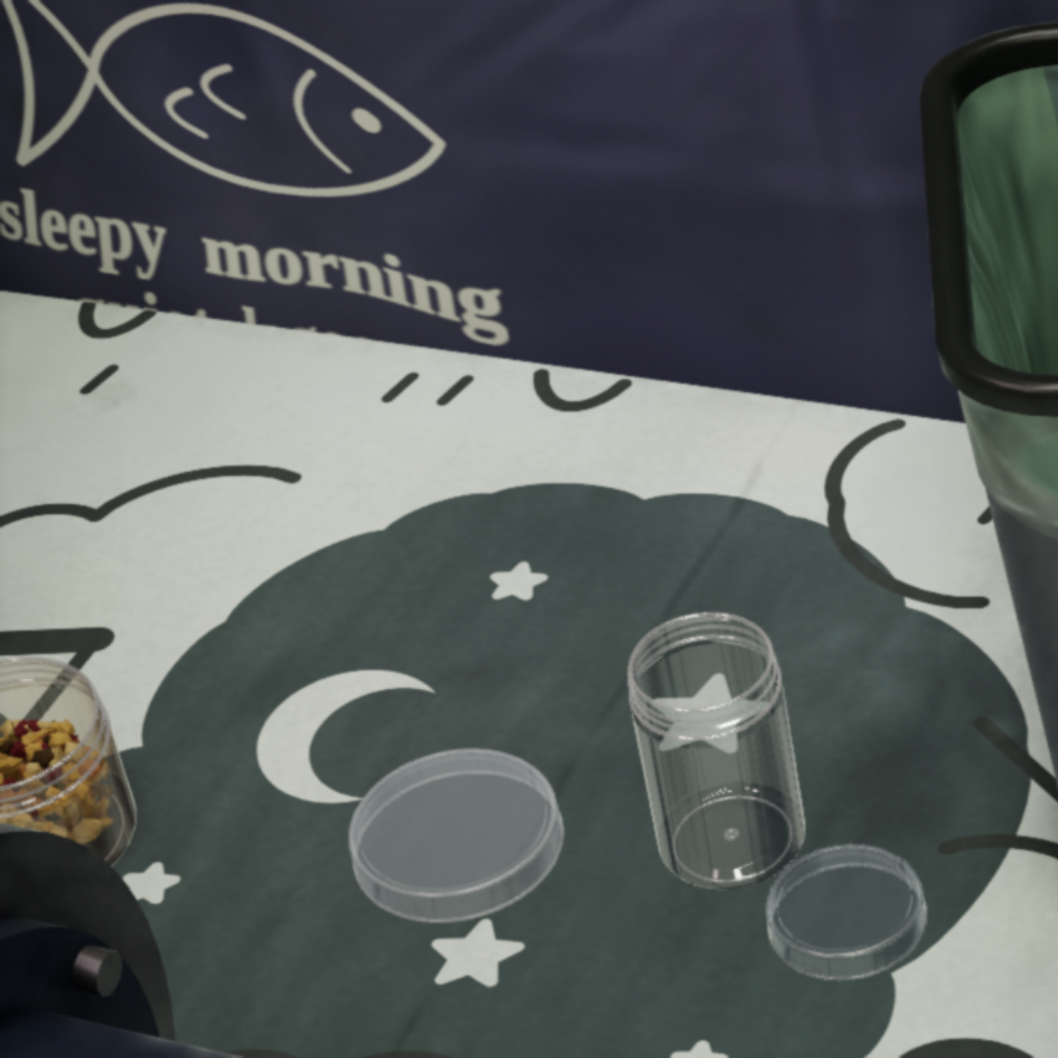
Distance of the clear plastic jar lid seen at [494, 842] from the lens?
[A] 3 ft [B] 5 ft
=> [B] 5 ft
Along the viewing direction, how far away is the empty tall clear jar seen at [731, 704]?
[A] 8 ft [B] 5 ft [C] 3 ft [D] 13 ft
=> [B] 5 ft
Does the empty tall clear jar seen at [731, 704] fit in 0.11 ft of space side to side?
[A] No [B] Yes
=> [A] No
